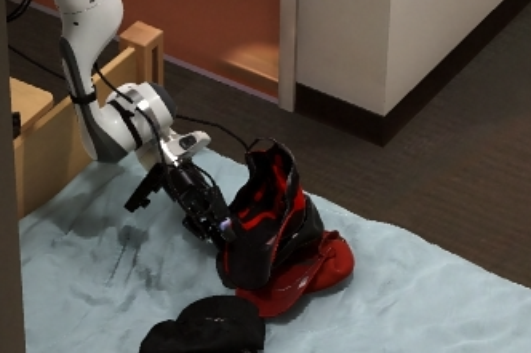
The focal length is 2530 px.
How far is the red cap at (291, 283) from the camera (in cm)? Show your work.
Physical size ≈ 21.4 cm
Opposite edges: (256, 306), (348, 246)
Size in the image = √((348 - 256)² + (306 - 246)²) = 110 px
Depth = focal length × physical size / size in the image = 2530 × 21.4 / 110 = 492.2 cm
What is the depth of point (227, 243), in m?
4.721
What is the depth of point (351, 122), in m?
6.392
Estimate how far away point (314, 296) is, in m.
4.712
